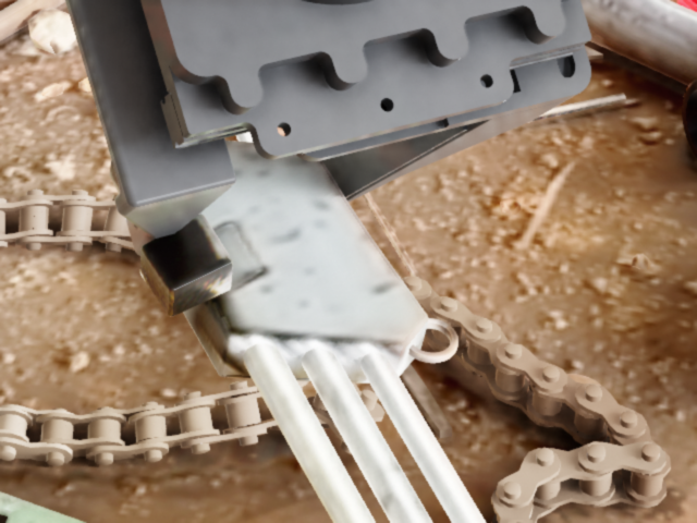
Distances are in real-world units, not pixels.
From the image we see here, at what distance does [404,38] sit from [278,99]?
27 mm

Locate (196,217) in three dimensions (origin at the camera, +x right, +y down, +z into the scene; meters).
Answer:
(-0.030, -0.009, 0.508)

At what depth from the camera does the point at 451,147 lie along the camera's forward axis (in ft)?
1.633

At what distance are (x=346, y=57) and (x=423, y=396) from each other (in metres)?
0.272

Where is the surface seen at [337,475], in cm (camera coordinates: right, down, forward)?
(-0.2, 4.0, 47.4)

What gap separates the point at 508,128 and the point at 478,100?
0.041m

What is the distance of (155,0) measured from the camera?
1.422 feet

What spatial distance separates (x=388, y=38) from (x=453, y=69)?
0.014 m

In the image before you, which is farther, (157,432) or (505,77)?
(157,432)

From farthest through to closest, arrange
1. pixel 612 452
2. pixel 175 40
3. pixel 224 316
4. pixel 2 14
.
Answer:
pixel 2 14
pixel 612 452
pixel 224 316
pixel 175 40

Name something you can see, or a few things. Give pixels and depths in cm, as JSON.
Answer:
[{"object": "brown metal chain", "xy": [618, 474], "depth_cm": 67.1}]

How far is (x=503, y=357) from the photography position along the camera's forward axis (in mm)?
693

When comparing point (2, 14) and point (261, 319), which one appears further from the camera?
point (2, 14)

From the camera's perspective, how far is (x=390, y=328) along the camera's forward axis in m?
0.504

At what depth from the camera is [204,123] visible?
1.428 feet

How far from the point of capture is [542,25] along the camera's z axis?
17.89 inches

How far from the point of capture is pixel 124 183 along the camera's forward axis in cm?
44.8

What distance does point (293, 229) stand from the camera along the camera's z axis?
52.2 cm
